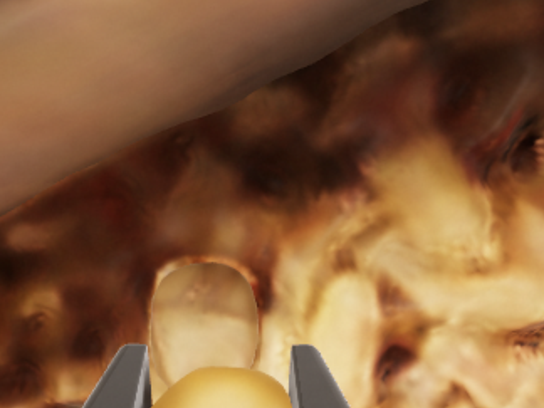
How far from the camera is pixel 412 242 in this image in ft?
0.650

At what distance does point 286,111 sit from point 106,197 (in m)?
0.048

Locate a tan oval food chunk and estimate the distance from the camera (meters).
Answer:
(209,324), 0.196 meters

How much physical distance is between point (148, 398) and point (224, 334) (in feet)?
0.254

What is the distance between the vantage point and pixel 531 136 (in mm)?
206

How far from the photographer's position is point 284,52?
0.187m

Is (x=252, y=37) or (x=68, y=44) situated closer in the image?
(x=68, y=44)

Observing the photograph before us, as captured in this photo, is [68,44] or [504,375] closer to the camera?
[68,44]

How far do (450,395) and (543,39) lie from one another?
7.9 centimetres

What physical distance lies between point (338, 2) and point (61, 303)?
10.2cm

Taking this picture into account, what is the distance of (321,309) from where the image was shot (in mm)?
197

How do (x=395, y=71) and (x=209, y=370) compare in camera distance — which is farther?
(x=395, y=71)

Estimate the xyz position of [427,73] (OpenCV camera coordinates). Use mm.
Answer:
(33, -28, 198)

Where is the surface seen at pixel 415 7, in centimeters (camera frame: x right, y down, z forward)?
(3.1, -4.2, 19.8)

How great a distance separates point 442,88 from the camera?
8.02 inches

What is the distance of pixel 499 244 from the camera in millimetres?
194

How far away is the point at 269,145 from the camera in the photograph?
210mm

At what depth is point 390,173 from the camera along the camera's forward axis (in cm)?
19.2
